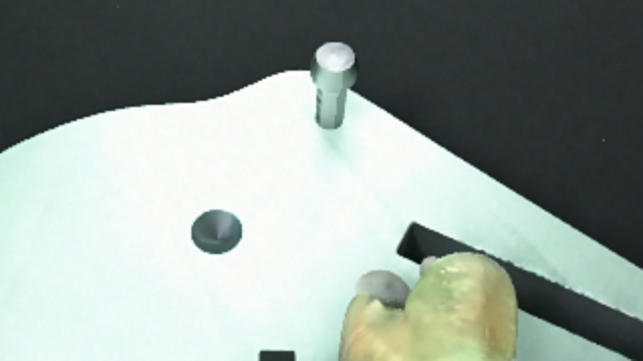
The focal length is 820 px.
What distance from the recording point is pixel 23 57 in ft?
0.869

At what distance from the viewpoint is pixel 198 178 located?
0.709 ft

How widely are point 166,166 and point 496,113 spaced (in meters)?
0.106

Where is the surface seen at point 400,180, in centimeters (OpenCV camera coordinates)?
(2.1, 0.0, 21.9)

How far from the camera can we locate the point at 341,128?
0.228m

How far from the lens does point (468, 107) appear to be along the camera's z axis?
0.262 m

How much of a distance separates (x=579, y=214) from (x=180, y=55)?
13.3 cm

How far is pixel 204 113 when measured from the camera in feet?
0.748

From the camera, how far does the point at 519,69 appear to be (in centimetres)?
27.2

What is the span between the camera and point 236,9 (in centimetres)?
28.1

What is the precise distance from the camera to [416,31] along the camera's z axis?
0.915ft

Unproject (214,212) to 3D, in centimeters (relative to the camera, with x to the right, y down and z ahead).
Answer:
(-2.8, 0.8, 21.1)

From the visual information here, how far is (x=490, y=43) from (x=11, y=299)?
0.564 ft

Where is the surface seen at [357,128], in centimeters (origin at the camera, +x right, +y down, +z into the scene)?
(1.0, -1.4, 22.8)

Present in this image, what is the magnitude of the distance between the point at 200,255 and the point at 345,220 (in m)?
0.038

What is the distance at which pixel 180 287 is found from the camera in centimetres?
19.8
